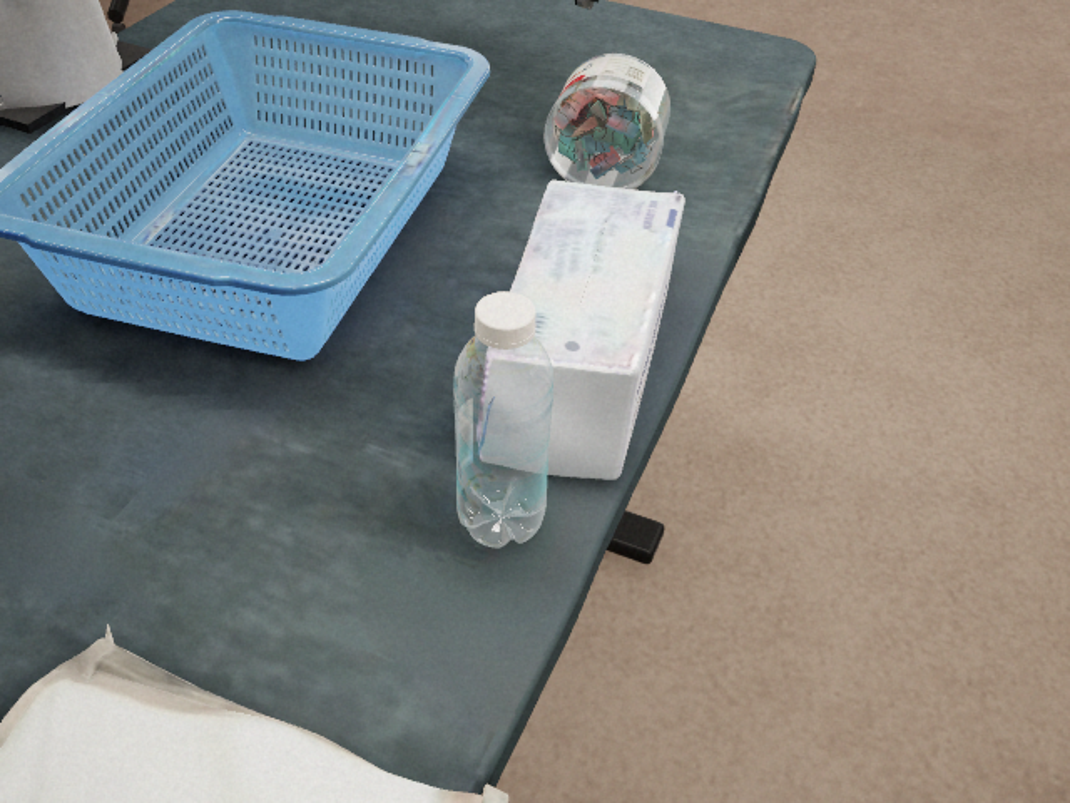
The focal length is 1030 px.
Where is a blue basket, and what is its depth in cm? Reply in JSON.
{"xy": [94, 258], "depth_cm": 63.7}
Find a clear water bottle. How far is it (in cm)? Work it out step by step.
Position in the image: (515, 450)
Edge pixels: (456, 440), (550, 440)
Apparent size = 550 - 456 = 94 px
True size ≈ 5.0 cm
Distance from the camera = focal length * true size / apparent size = 1030 * 5.0 / 94 = 54.8 cm
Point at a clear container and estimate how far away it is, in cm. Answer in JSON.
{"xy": [604, 64], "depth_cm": 85.4}
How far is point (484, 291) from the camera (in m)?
0.783
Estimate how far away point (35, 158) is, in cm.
71.0
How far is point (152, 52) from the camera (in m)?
0.831
